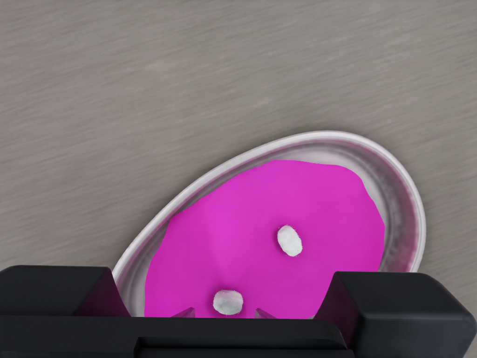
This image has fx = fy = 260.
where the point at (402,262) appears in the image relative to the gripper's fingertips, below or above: Above
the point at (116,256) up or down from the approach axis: Up
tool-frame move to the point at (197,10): Left by 1.6 cm, then up by 16.2 cm, then forward by 7.8 cm
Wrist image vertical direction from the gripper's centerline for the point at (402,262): Up
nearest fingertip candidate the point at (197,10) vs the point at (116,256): The point at (116,256)
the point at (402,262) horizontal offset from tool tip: Right by 10.7 cm
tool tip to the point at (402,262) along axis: 1.7 cm
